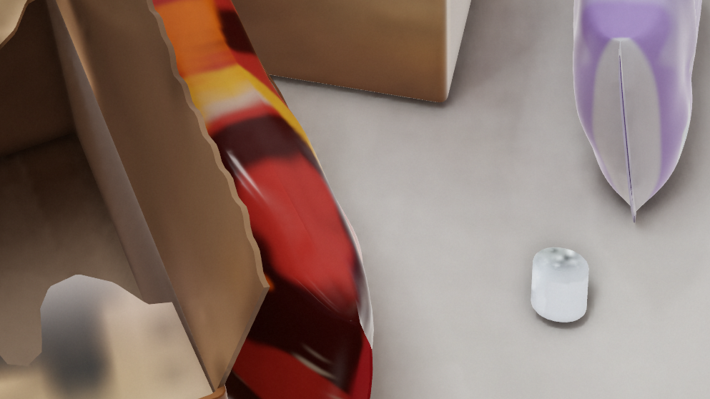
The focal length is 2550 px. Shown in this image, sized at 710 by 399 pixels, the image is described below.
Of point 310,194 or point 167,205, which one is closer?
point 167,205

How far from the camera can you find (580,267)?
36.71 inches

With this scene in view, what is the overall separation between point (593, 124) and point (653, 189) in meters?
0.05

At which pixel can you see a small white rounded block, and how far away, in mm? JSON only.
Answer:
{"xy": [550, 267], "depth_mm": 932}

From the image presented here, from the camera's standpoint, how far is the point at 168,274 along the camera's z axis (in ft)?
2.62

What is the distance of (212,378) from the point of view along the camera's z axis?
0.78 metres

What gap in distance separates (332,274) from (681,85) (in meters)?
0.17

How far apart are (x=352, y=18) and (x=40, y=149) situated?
0.13 meters

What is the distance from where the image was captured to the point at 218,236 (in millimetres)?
763

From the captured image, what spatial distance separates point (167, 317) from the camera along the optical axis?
31.11 inches

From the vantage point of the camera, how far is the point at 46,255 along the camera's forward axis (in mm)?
962

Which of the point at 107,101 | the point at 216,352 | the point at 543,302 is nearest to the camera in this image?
the point at 216,352

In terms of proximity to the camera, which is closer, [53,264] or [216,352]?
[216,352]

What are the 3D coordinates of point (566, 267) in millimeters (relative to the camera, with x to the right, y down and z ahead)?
(77, 25, 932)

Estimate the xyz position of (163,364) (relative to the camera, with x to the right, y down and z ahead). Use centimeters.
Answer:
(-5.9, 5.1, 78.3)

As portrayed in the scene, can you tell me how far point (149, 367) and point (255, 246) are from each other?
6.4cm

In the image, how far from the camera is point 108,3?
2.683 feet

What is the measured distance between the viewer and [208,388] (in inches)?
30.68

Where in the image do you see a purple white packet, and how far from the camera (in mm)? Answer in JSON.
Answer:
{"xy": [640, 79], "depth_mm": 891}
